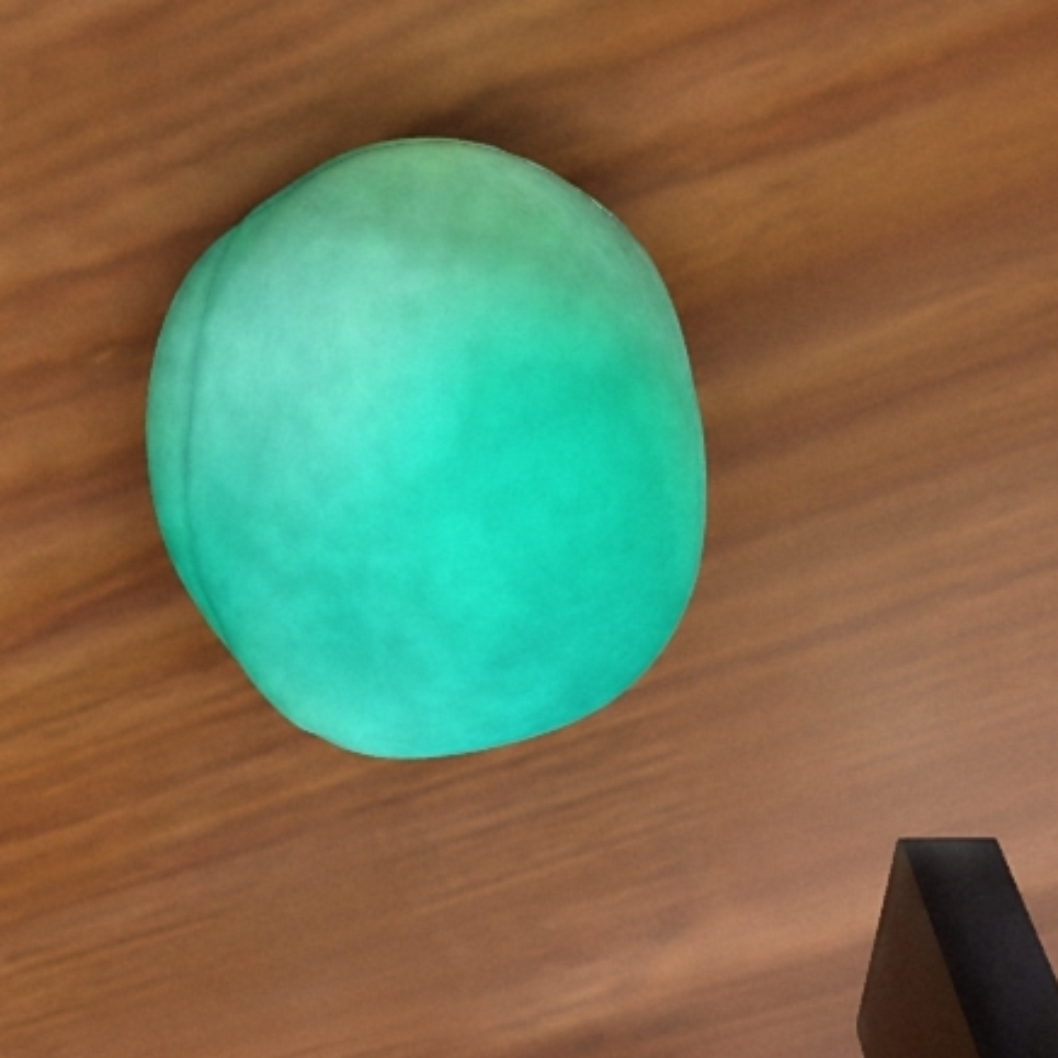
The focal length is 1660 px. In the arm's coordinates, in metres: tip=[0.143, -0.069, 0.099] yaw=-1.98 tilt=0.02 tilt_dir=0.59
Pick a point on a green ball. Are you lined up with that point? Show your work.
Green ball: pixel (452, 343)
Spot straight below the gripper: (329, 581)
Gap right in the image ≈ 0.011 m
Gap up in the image ≈ 0.021 m
Image right, in the arm's axes = (cos(yaw), sin(yaw)) = (cos(-1.98), sin(-1.98)) = (-0.398, -0.917)
Image up, in the arm's axes = (-sin(yaw), cos(yaw)) = (0.917, -0.398)
Move = gap right * image right + gap up * image up = 0.011 * (-0.398, -0.917) + 0.021 * (0.917, -0.398) = (0.015, -0.018) m
Target = tip + move = (0.143, -0.069) + (0.015, -0.018) = (0.158, -0.087) m
Length of the move = sqrt(0.015^2 + (-0.018)^2) = 0.023 m
Lined up (within 0.02 m)? 0.023 >= 0.02, so no
